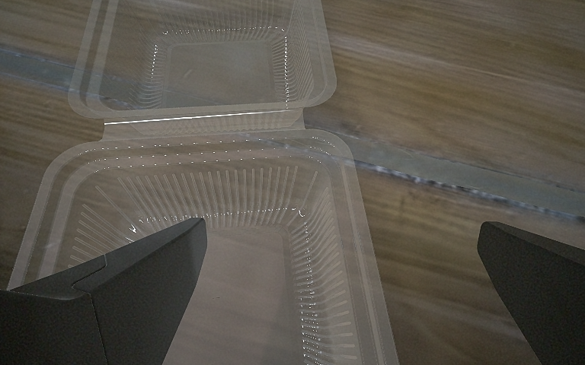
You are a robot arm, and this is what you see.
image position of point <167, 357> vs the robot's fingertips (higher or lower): lower
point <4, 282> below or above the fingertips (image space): below
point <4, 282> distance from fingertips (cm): 16.8
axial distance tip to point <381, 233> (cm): 6.9
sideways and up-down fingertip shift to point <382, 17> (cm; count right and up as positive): +4.8, +8.4
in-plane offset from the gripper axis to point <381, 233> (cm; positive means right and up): +3.0, -3.5
